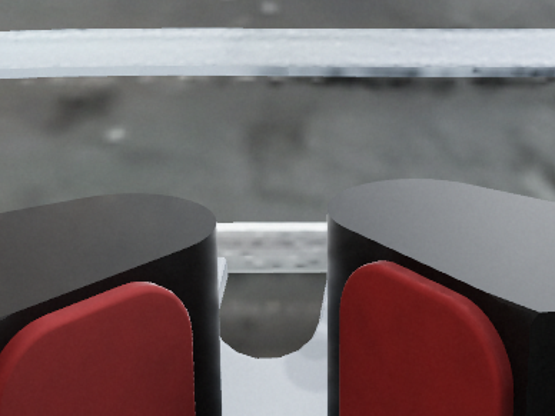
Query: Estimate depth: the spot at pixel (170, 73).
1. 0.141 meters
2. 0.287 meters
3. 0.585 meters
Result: 2.
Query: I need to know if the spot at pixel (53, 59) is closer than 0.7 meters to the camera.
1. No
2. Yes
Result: 2.
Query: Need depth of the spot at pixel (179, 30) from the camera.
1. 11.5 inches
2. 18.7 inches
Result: 1.
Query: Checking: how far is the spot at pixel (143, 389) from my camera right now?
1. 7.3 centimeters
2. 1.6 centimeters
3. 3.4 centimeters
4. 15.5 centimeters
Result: 4.
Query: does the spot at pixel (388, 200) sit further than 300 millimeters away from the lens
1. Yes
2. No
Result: 2.
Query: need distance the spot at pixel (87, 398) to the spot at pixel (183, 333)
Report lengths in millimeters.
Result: 15 millimeters
